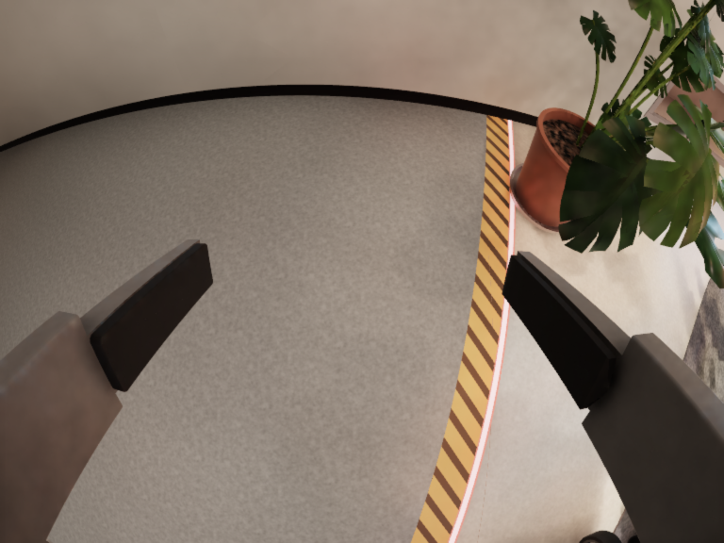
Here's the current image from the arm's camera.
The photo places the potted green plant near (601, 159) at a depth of 312 millimetres.
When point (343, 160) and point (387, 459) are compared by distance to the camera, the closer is point (387, 459).
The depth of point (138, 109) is 921 millimetres.
